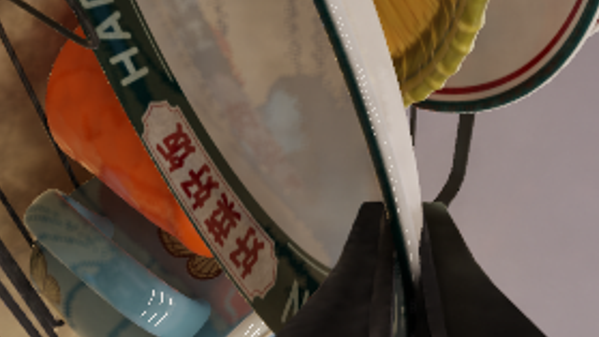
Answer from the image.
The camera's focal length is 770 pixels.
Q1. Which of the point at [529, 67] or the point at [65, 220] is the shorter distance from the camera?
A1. The point at [529, 67]

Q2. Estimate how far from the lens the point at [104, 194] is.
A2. Roughly 14.3 in

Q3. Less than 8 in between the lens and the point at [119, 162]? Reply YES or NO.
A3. NO

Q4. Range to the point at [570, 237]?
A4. Roughly 20.0 in

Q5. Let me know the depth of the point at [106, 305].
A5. Roughly 13.3 in

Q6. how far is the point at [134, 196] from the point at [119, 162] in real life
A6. Roughly 0.6 in

